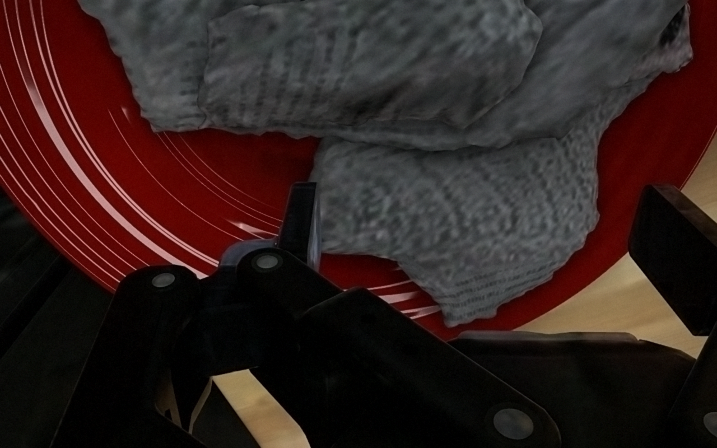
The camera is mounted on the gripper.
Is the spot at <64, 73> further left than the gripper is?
yes
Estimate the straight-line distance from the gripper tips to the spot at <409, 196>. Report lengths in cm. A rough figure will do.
approx. 3 cm
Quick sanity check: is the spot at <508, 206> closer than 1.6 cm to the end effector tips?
no
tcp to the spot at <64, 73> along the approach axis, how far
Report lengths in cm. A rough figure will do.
approx. 5 cm
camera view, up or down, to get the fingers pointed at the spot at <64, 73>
up
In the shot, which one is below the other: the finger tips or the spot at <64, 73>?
the finger tips
